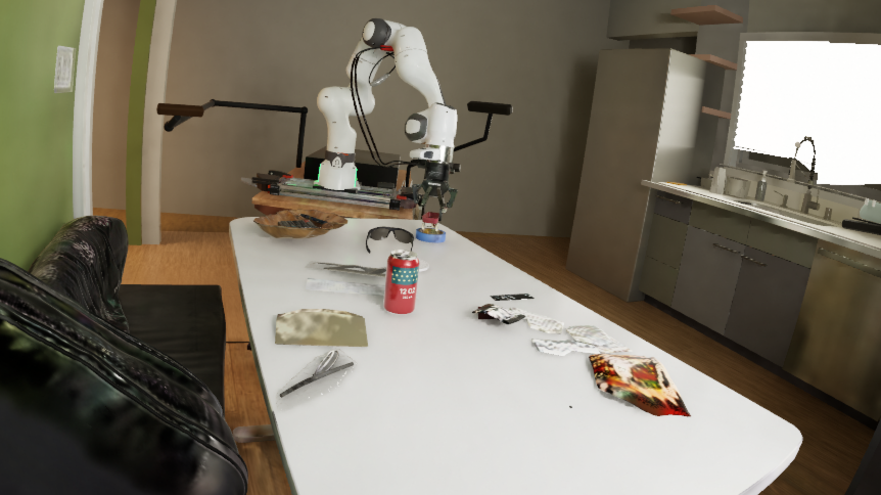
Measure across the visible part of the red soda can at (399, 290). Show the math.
Physical size ≈ 13.3 cm
Endpoints: (397, 314), (404, 249)
Size in the image = sqrt((404 - 397)^2 + (314 - 249)^2) = 65 px
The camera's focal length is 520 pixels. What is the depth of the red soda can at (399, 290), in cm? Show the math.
Depth = focal length * physical size / size in the image = 520 * 13.3 / 65 = 106.4 cm
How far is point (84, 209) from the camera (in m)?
1.356
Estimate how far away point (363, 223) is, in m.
1.747
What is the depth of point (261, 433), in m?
1.563
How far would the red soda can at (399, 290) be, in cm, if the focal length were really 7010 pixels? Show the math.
Depth = focal length * physical size / size in the image = 7010 * 13.3 / 65 = 1434.4 cm
